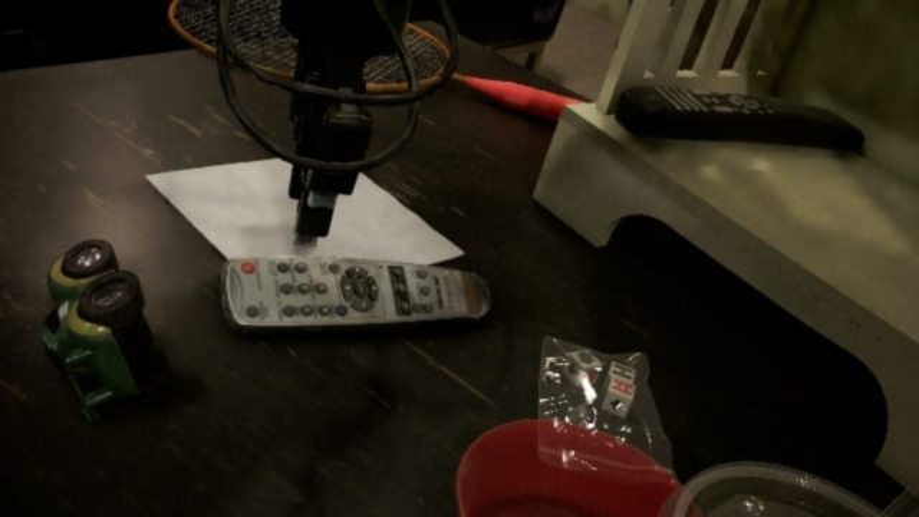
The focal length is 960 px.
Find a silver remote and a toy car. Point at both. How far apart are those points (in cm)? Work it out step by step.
Silver remote: pixel (267, 293), depth ≈ 55.1 cm
Toy car: pixel (108, 354), depth ≈ 44.7 cm
Difference across the image ≈ 5.9 cm
Depth difference = 55.1 - 44.7 = 10.4 cm
Distance = √(difference across the image² + depth difference²) = √(5.9² + 10.4²) = 12.0 cm
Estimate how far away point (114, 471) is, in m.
0.438
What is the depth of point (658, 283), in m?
0.731
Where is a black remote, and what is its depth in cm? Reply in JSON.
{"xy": [659, 121], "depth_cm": 72.7}
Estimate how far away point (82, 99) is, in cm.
74.8
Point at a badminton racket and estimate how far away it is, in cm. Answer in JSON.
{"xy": [509, 95], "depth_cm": 95.6}
